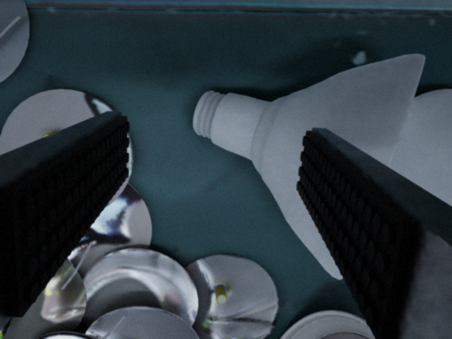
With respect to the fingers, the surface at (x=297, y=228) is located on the right.
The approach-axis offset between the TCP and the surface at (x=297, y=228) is 5.9 cm.
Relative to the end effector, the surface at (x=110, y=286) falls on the left.
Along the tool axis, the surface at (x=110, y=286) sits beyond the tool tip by 11.3 cm.
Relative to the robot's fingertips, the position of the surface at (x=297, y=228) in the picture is lower.
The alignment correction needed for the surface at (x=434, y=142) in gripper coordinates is 11.6 cm to the right and 1.6 cm down.
